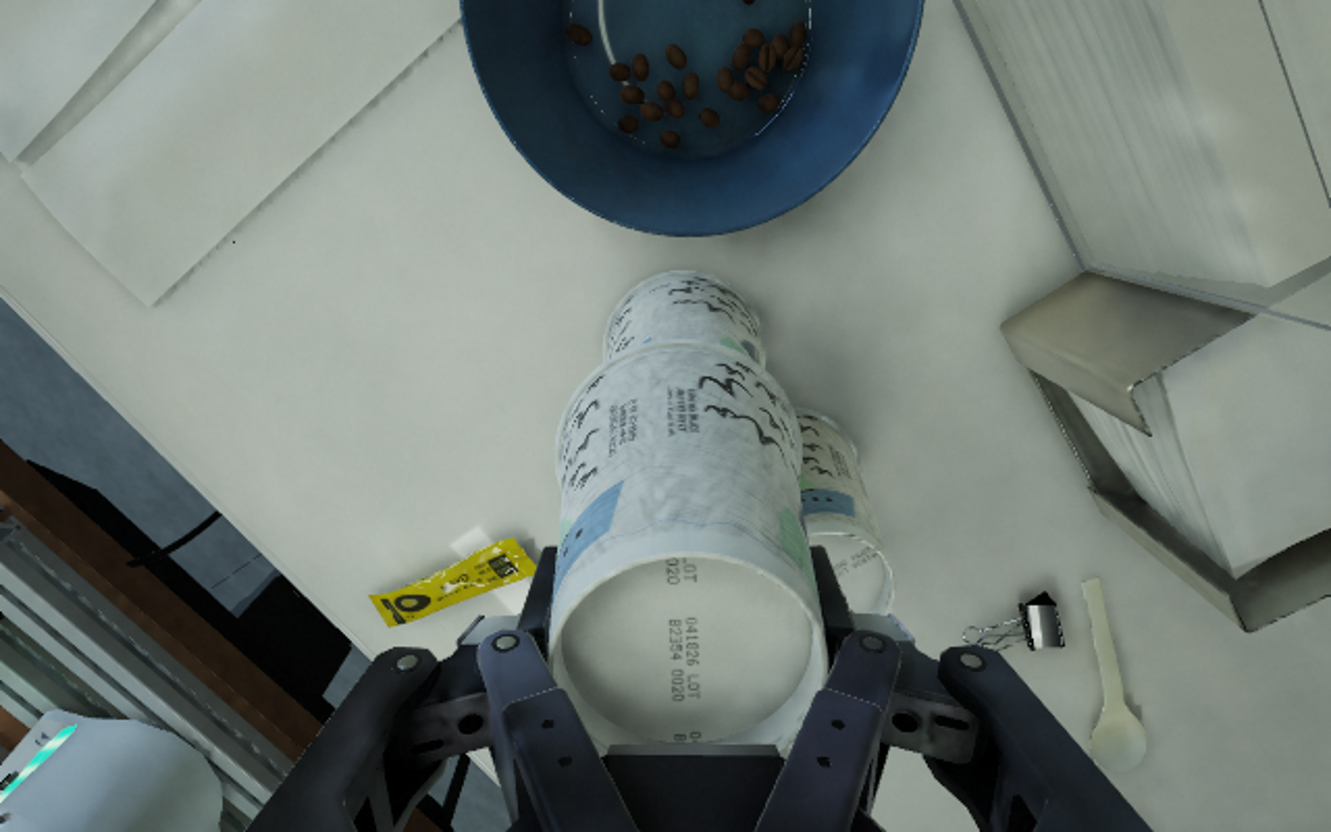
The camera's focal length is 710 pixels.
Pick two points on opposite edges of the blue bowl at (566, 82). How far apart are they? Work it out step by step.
Actual size ≈ 15.6 cm
Opposite edges: (494, 118), (885, 118)
Size in the image = 885 − 494 = 391 px
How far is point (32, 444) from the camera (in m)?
1.337
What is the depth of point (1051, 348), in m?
0.329
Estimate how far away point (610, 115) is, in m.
0.340
